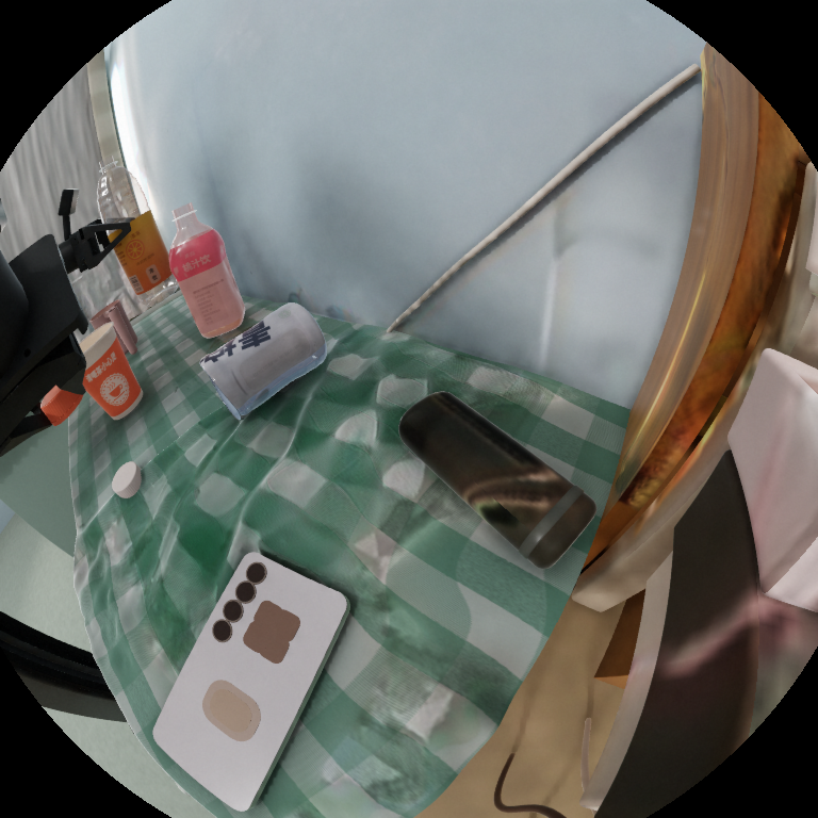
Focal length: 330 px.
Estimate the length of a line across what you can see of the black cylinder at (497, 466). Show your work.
True span ≈ 4.9 cm
Opposite edges: (467, 503), (518, 442)
Span in the image = √((518 - 467)² + (503 - 442)²) = 80 px
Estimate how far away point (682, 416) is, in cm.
10.7
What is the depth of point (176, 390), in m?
0.34
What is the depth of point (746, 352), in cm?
10.8
